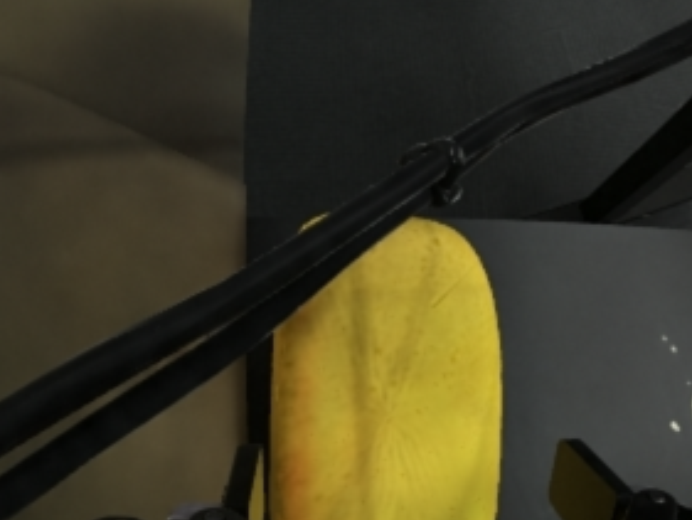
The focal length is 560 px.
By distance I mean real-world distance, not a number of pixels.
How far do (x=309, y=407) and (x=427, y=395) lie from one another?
1.53 inches

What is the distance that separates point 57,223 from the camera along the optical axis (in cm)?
15.4

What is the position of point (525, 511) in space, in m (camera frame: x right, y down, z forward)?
(0.088, 0.119, 0.242)

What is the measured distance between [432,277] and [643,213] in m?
0.999

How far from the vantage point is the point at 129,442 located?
16.1cm

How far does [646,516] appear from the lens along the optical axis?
0.101 metres

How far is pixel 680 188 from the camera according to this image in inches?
40.55

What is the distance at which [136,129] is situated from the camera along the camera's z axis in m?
0.192

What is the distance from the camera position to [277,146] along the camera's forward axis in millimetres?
1106

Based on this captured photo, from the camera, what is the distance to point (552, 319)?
271mm

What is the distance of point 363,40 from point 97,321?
1159mm

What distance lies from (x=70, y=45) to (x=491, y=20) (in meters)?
1.257

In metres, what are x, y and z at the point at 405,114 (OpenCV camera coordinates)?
(0.123, -0.303, 1.141)

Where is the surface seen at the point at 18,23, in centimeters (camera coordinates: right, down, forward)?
(-10.5, -8.0, 15.1)

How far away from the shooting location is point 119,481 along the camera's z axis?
0.504 feet

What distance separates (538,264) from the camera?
10.98 inches

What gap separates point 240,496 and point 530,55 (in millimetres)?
1301
